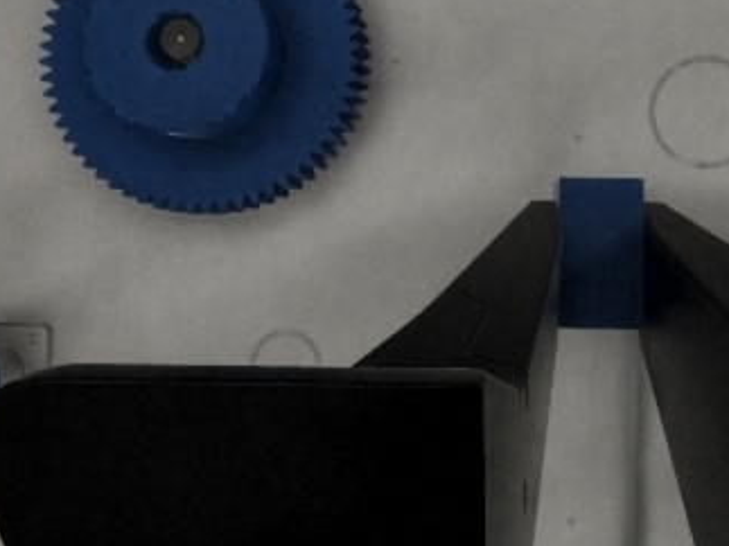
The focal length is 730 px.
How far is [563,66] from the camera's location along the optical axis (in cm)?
14.1

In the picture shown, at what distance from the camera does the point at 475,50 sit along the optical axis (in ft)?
0.476

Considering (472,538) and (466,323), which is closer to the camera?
(472,538)

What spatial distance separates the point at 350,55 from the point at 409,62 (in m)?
0.014

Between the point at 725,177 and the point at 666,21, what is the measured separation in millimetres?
34

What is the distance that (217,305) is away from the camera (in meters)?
0.161

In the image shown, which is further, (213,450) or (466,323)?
(466,323)

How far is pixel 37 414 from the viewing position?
0.145 ft

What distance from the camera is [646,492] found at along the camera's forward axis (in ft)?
0.444

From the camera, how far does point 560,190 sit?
9.8 centimetres

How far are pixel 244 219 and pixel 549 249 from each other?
3.37 inches

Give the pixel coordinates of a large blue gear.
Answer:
(253, 80)

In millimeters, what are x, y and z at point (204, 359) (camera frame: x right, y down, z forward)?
(-31, 17, 162)

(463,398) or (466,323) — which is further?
(466,323)

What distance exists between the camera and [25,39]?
16.5 cm

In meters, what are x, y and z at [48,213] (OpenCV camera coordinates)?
(-0.063, -0.014, 0.167)

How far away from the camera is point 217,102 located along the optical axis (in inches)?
5.36

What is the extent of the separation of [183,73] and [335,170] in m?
0.034
